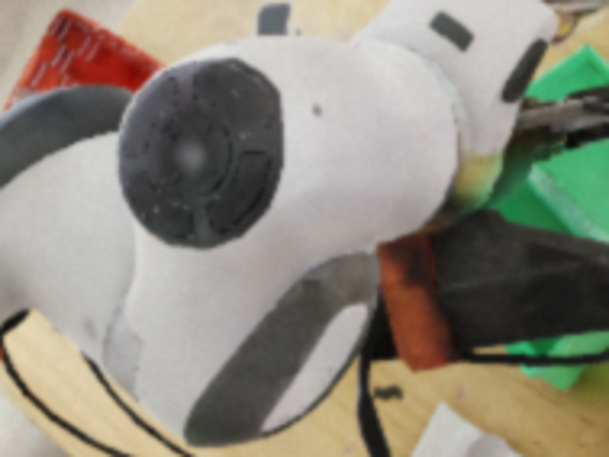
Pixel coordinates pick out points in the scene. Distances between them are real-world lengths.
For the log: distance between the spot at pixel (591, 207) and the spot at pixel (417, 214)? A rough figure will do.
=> 10 inches
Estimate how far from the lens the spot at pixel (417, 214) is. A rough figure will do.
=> 25 inches
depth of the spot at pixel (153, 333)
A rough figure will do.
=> 23 inches
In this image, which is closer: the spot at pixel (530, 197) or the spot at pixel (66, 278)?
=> the spot at pixel (66, 278)
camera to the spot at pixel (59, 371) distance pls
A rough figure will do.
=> 41 inches
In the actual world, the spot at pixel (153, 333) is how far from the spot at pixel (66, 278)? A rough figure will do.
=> 2 inches
